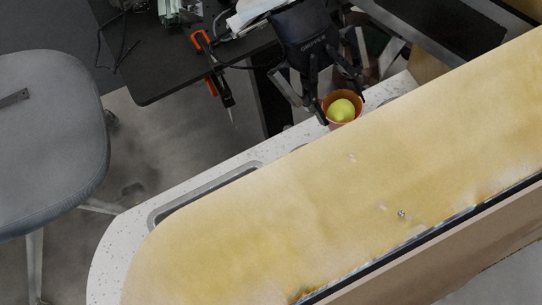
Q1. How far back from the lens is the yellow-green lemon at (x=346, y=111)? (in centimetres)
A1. Approximately 76.7 cm.

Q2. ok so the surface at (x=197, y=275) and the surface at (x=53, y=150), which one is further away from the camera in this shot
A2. The surface at (x=53, y=150) is deeper.

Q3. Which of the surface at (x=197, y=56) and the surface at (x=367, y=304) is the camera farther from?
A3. That's the surface at (x=197, y=56).

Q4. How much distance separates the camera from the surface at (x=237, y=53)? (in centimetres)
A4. Roughly 104.0 cm from the viewpoint.

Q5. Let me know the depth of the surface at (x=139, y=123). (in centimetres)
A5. 180.9 cm, roughly.

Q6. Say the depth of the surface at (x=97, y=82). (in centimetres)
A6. The surface at (x=97, y=82) sits about 188.6 cm away.

